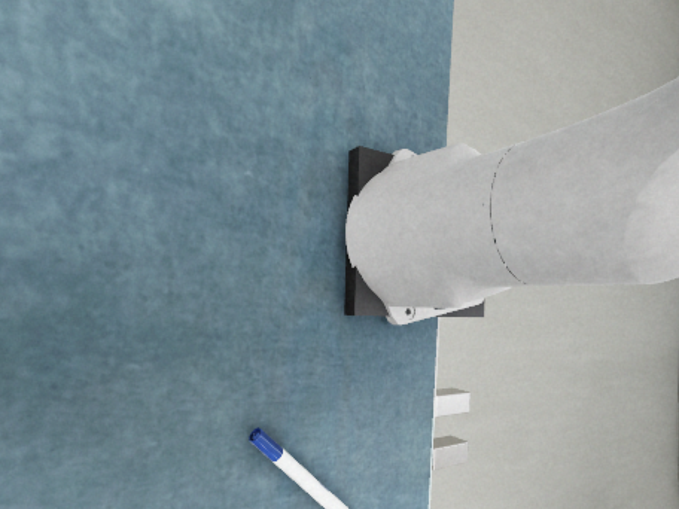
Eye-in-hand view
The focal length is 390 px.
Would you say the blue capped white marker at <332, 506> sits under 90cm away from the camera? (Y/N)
Y
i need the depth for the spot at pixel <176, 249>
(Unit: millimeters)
roughly 309mm
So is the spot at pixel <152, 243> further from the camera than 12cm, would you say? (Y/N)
Y
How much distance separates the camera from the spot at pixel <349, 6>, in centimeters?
roughly 44.9cm
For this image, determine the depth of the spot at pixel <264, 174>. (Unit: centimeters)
roughly 36.7cm
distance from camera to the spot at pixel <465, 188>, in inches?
roughly 12.8in
